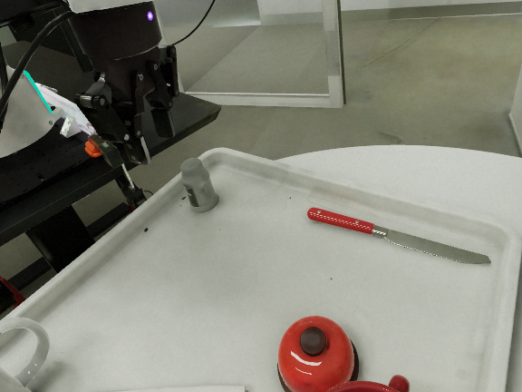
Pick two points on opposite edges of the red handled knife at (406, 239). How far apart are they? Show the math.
Physical size ≈ 20.8 cm
Edge pixels: (307, 212), (489, 263)
Apparent size = √((489 − 307)² + (263 − 212)²) = 189 px
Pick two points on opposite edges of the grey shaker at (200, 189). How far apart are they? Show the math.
Physical size ≈ 3.5 cm
Edge pixels: (187, 194), (212, 186)
Apparent size = √((212 − 187)² + (194 − 186)²) = 26 px
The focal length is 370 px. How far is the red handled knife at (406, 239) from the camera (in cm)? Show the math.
Depth = focal length × physical size ÷ apparent size = 370 × 20.8 ÷ 189 = 40.7 cm
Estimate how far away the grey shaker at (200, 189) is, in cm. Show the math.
Depth = focal length × physical size ÷ apparent size = 370 × 3.5 ÷ 26 = 49.8 cm
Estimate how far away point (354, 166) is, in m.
0.562
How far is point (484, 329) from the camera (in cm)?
33.1
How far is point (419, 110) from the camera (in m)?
2.062
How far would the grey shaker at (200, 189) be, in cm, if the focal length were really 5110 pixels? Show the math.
Depth = focal length × physical size ÷ apparent size = 5110 × 3.5 ÷ 26 = 687.9 cm
